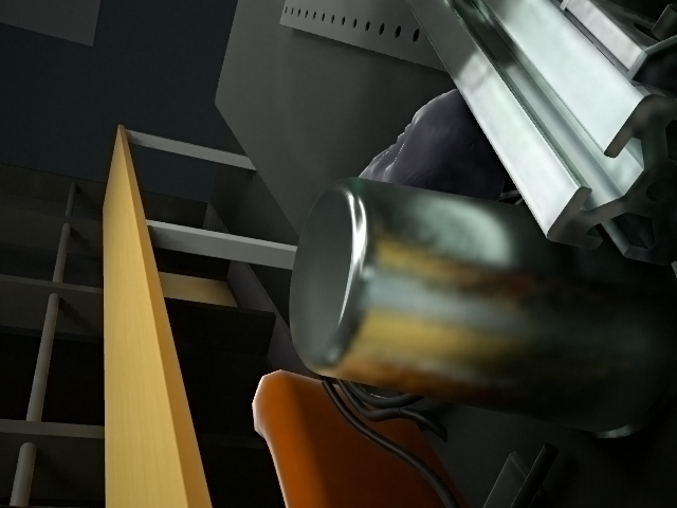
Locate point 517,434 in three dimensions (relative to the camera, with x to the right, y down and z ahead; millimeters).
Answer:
(62, 62, 239)

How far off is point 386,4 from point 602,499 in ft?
0.947

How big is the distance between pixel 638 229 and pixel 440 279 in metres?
0.055

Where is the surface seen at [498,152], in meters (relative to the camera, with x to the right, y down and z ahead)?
(0.043, -0.027, 0.185)

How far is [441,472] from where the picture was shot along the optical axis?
0.510 metres

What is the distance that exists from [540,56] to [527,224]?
0.139 ft

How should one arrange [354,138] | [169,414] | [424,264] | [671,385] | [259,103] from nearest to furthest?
[424,264] < [671,385] < [354,138] < [259,103] < [169,414]

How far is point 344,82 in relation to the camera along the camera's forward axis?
1.558 feet

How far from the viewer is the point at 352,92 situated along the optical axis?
455 mm

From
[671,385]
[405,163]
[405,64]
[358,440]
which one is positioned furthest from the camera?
[358,440]

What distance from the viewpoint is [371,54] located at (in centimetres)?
43.5

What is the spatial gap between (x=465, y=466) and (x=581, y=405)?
9.3 centimetres

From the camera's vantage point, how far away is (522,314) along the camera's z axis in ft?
0.545

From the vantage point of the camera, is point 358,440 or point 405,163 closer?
point 405,163

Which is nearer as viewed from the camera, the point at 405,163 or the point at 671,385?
the point at 671,385

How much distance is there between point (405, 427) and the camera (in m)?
0.540

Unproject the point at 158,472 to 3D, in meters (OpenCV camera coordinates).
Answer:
(-0.243, 0.295, 0.940)

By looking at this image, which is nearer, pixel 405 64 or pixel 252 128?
pixel 405 64

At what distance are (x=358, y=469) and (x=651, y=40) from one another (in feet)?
1.190

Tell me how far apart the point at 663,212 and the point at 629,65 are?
0.038 metres

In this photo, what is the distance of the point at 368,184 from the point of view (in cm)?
17.0

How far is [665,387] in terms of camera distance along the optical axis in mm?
181

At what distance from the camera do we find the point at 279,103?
632 millimetres
